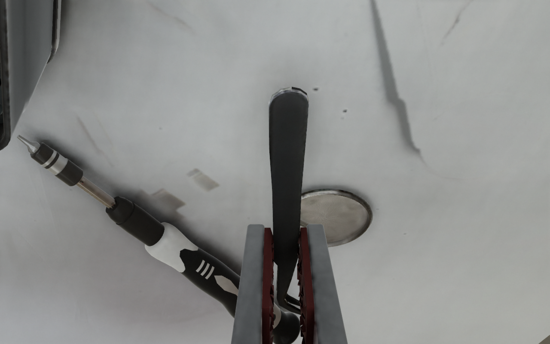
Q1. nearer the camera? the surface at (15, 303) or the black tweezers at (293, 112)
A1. the black tweezers at (293, 112)

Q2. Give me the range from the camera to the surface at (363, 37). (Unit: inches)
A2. approx. 6.3 inches

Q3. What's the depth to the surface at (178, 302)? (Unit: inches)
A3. approx. 11.2 inches

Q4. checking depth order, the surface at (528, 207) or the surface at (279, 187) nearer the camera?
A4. the surface at (279, 187)

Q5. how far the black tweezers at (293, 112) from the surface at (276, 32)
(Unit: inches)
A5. approx. 1.3 inches

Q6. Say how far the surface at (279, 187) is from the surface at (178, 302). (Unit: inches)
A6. approx. 6.0 inches

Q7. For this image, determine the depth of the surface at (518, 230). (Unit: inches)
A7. approx. 9.2 inches

